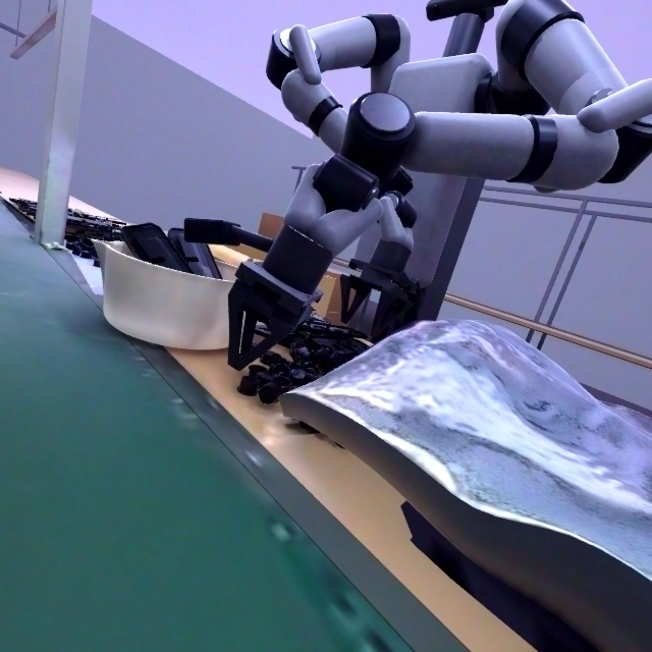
Question: What's the distance from my viewpoint to the post located at column 53, row 174 in inches? Return JSON.
Answer: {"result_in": 27.1}

Question: Between the spot at column 556, row 22 and the post located at column 53, row 174, what's the distance in inches? Return JSON.
Answer: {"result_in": 32.8}

Question: camera-to-spot at column 438, row 230 minus camera-to-black plate located at column 326, row 326 in inches? Return JSON.
Answer: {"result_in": 6.2}

Question: Check whether the spot at column 375, row 631 lies at a greater depth than the spot at column 391, row 263. Return JSON.
Answer: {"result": false}

Question: Depth of the spot at column 556, row 22 from the viewer in inches? Return JSON.
Answer: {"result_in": 19.2}

Question: Is it the case that the spot at column 424, row 594 lies farther from the camera than the spot at column 284, row 502? Return JSON.
Answer: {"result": false}

Question: please estimate depth for the spot at column 212, row 338
Give it in inches. Return JSON.
Answer: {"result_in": 16.3}

